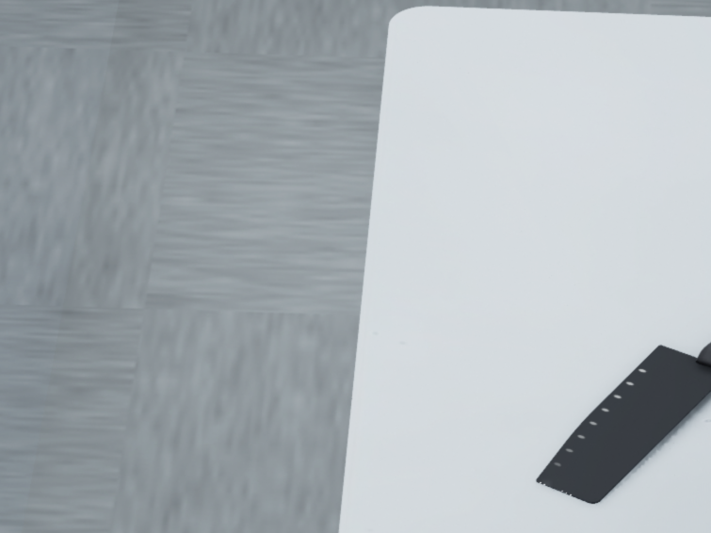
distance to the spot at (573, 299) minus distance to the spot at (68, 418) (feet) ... -4.1
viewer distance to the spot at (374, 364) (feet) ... 10.6
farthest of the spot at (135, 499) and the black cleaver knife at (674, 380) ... spot at (135, 499)
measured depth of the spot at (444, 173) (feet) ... 11.3
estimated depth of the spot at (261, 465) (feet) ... 14.7
